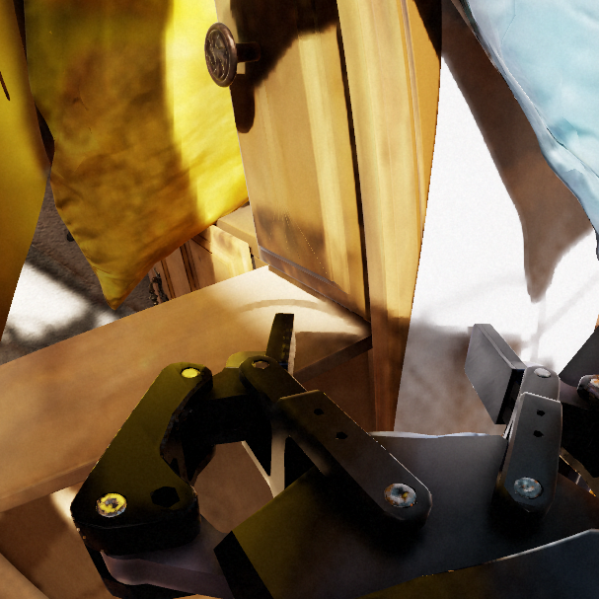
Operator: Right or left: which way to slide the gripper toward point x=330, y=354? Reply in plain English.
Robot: Aligning the TCP with point x=330, y=354 requires a shift to the left.
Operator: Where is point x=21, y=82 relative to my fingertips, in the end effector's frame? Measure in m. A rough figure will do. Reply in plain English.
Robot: In the end effector's own frame, reaching point x=21, y=82 takes a move of 0.27 m left, 0.14 m up and 0.16 m forward.
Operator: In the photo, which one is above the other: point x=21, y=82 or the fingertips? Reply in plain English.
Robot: In the photo, point x=21, y=82 is above the fingertips.
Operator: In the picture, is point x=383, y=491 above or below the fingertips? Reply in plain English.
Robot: Point x=383, y=491 appears below the fingertips in the picture.
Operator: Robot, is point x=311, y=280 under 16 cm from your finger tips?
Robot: yes
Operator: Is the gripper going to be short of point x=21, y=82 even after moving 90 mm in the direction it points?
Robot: yes
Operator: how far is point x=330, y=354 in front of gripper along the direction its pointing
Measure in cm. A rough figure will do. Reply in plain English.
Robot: For the fingertips to be even with point x=330, y=354, the arm must advance 4 cm.
